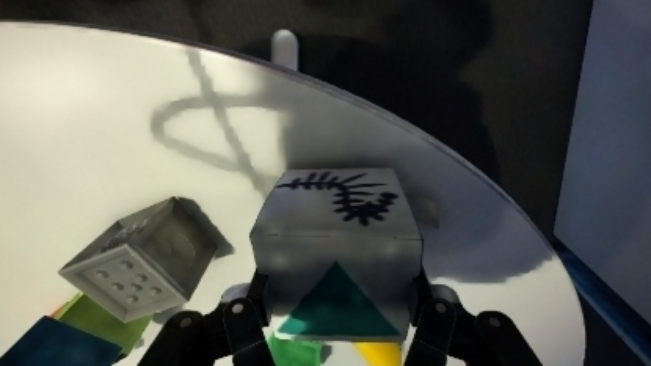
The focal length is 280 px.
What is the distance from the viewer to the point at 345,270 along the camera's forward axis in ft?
0.405

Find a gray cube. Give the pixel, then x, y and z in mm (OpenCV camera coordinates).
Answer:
[168, 247], at (-103, 43, 187)

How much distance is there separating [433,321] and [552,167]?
1.178 metres

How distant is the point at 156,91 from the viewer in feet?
0.566

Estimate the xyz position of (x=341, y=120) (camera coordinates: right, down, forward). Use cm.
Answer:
(1.1, -3.9, 17.5)

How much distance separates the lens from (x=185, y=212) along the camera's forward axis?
21.0 cm

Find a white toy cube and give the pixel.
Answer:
(363, 252)

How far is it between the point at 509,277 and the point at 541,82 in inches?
34.85

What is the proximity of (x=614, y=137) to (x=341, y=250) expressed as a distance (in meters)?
1.023

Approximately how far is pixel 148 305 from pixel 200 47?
0.167 m

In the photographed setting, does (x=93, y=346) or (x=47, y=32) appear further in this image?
(x=93, y=346)

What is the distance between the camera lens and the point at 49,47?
164 millimetres

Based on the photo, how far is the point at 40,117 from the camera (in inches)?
7.21

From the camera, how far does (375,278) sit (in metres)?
0.124

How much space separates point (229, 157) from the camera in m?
0.191

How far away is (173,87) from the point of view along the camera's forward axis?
171mm

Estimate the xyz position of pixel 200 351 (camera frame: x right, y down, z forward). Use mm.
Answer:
(-49, 66, 107)

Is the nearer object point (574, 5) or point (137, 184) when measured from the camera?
point (137, 184)
